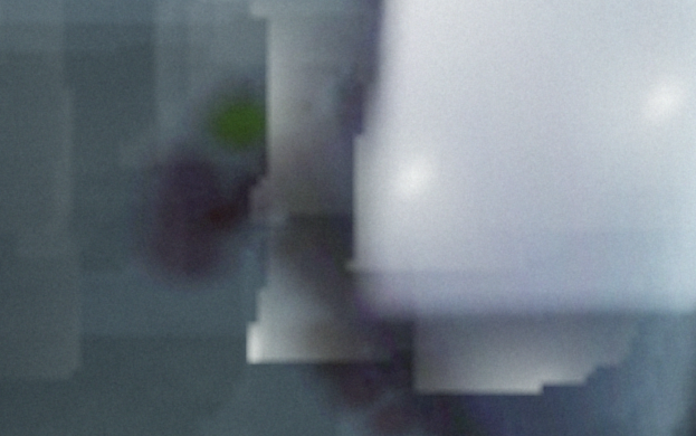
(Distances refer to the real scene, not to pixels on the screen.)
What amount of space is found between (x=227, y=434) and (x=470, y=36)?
0.034m

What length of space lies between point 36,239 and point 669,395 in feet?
0.157

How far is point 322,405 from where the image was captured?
6.0 centimetres

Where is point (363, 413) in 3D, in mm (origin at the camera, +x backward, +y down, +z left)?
(-61, 15, -1)

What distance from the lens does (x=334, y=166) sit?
0.174ft

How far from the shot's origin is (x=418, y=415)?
61mm

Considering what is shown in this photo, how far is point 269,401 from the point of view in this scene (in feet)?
0.196

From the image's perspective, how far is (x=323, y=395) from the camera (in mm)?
60

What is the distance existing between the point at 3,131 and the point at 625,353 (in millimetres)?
46

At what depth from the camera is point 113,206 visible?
5.3 centimetres

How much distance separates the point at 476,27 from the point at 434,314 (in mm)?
20

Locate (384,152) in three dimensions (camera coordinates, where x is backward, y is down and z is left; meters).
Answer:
(-0.053, -0.004, -0.002)

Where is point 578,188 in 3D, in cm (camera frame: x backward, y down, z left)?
(-5.5, -0.2, -1.6)

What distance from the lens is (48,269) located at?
55 millimetres

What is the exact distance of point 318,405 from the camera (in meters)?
0.060

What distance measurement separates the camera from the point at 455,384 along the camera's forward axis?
60 mm
